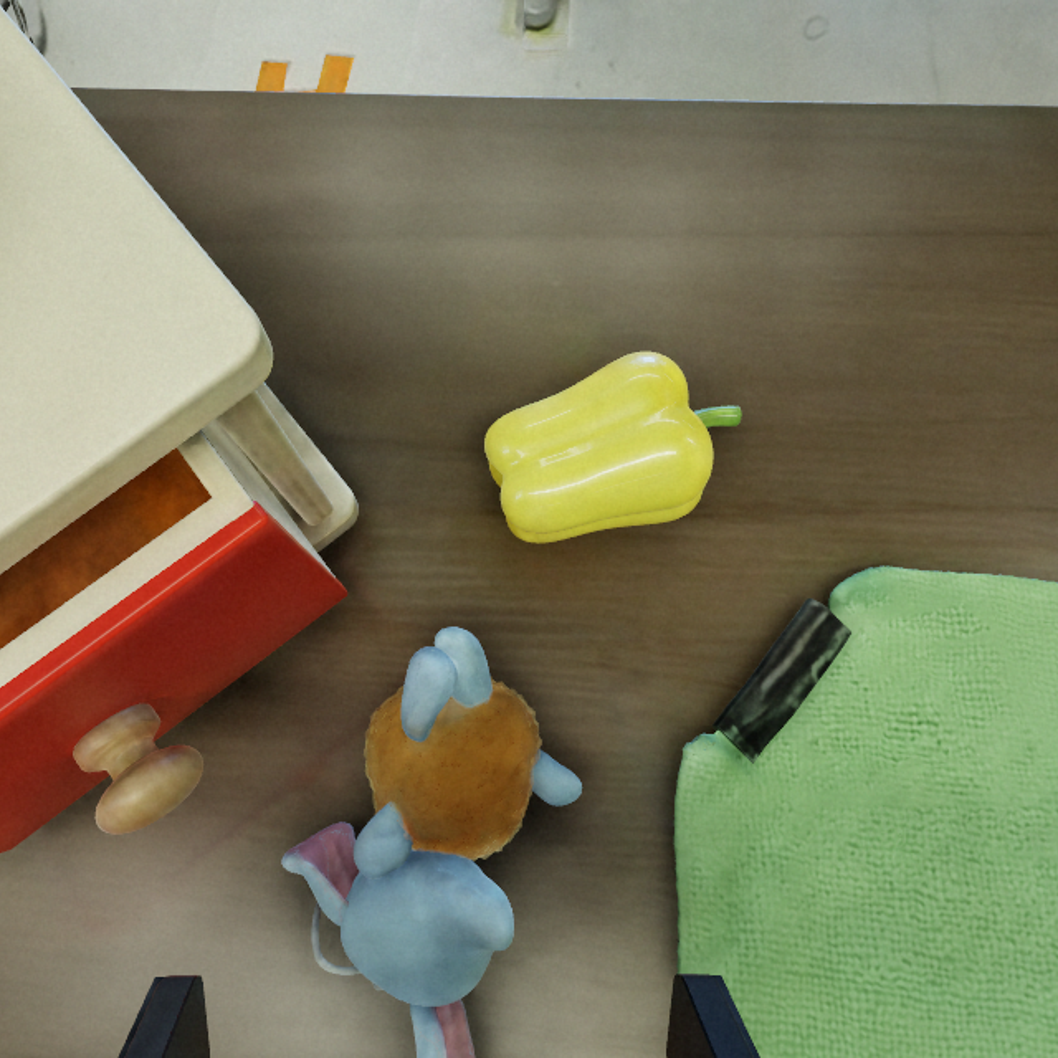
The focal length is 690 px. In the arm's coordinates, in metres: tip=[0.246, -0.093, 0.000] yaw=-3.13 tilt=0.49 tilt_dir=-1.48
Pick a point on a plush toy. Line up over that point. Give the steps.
Plush toy: at (386, 895)
Spot straight below the gripper: (442, 936)
Offset right in the image ≈ -0.014 m
Offset up in the image ≈ 0.005 m
Image right, in the arm's axes = (cos(yaw), sin(yaw)) = (cos(-3.13), sin(-3.13)) = (-1.000, -0.012)
Image up, in the arm's axes = (-sin(yaw), cos(yaw)) = (0.012, -1.000)
Move = offset right × image right + offset up × image up = -0.014 × (-1.000, -0.012) + 0.005 × (0.012, -1.000) = (0.014, -0.005) m
Goal = tip + move = (0.246, -0.093) + (0.014, -0.005) = (0.260, -0.098) m
Length of the move = √(0.014² + (-0.005)²) = 0.015 m
Lined up already (within 0.02 m)? 0.015 < 0.02, so yes
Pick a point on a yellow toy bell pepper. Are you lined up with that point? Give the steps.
Yellow toy bell pepper: at (630, 467)
Spot straight below the gripper: (442, 936)
Offset right in the image ≈ 0.048 m
Offset up in the image ≈ 0.107 m
Image right, in the arm's axes = (cos(yaw), sin(yaw)) = (cos(-3.13), sin(-3.13)) = (-1.000, -0.012)
Image up, in the arm's axes = (-sin(yaw), cos(yaw)) = (0.012, -1.000)
Move = offset right × image right + offset up × image up = 0.048 × (-1.000, -0.012) + 0.107 × (0.012, -1.000) = (-0.047, -0.108) m
Goal = tip + move = (0.246, -0.093) + (-0.047, -0.108) = (0.199, -0.201) m
Length of the move = √((-0.047)² + (-0.108)²) = 0.118 m
Lined up (within 0.02 m)? 0.118 ≥ 0.02, so no
